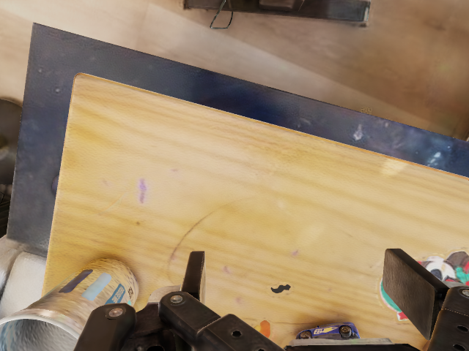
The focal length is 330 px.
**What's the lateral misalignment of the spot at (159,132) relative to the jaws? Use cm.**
left 9.7

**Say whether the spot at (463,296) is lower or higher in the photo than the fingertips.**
Lower

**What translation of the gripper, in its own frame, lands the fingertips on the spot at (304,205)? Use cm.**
right 4.8, then down 2.3, then forward 15.9

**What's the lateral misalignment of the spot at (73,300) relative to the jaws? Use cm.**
left 15.7

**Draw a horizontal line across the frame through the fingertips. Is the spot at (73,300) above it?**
No

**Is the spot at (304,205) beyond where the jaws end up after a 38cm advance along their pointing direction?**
No

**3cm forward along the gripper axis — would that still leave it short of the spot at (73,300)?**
Yes

